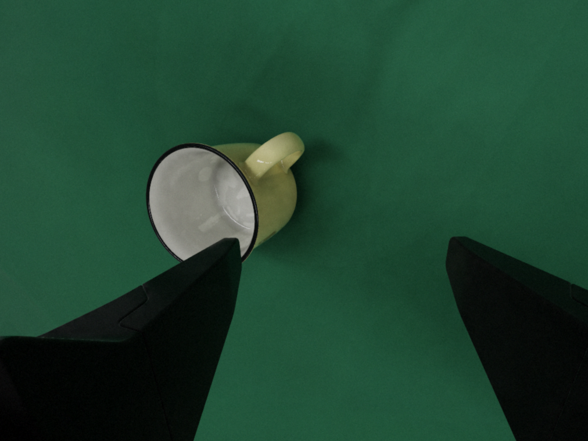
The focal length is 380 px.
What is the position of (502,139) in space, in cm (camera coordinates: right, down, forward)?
(14.8, -5.7, 26.3)

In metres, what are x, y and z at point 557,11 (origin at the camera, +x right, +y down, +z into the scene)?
(0.166, -0.131, 0.232)

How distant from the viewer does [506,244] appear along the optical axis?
0.916ft

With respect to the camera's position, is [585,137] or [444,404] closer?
[585,137]

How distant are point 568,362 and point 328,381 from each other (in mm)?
340

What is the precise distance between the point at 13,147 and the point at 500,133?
522 mm

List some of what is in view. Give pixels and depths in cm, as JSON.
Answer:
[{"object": "yellow mug", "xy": [204, 209], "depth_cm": 34.3}]

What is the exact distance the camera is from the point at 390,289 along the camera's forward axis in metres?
0.321

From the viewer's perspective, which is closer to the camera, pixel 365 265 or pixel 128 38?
pixel 365 265

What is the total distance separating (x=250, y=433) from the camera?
44.0 centimetres

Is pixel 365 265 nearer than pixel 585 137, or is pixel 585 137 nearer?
pixel 585 137

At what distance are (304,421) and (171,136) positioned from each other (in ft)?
1.067

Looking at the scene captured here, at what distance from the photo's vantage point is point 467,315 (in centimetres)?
9.4

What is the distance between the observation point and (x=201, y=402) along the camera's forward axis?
0.084 metres

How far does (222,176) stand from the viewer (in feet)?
1.152

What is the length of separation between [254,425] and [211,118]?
1.114ft

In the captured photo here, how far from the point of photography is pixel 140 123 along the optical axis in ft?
1.262

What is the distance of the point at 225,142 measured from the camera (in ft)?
1.154
